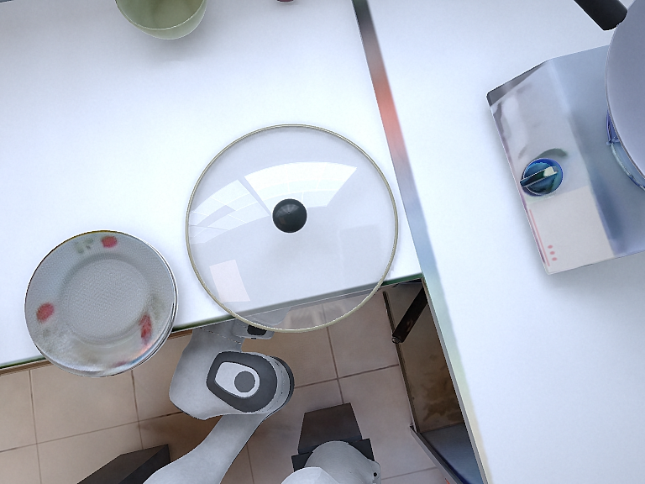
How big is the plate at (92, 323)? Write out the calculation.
Actual span ≈ 20.4 cm
Edges: (46, 357), (154, 249)
Span in the image = √((154 − 46)² + (357 − 249)²) = 153 px
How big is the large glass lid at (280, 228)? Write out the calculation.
Actual span ≈ 31.7 cm
Edges: (185, 228), (397, 228)
Span in the image = 397 − 185 = 212 px
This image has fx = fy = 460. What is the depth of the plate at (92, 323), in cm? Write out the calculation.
Depth = focal length × actual span / span in the image = 460 × 20.4 / 153 = 61.3 cm
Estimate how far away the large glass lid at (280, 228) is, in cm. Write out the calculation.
Depth = focal length × actual span / span in the image = 460 × 31.7 / 212 = 68.8 cm
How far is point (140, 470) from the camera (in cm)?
114.6
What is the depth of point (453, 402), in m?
1.289
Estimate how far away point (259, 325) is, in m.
0.667
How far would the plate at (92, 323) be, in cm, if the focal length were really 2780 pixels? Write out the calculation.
Depth = focal length × actual span / span in the image = 2780 × 20.4 / 153 = 370.7 cm
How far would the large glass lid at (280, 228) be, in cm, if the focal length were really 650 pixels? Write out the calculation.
Depth = focal length × actual span / span in the image = 650 × 31.7 / 212 = 97.2 cm
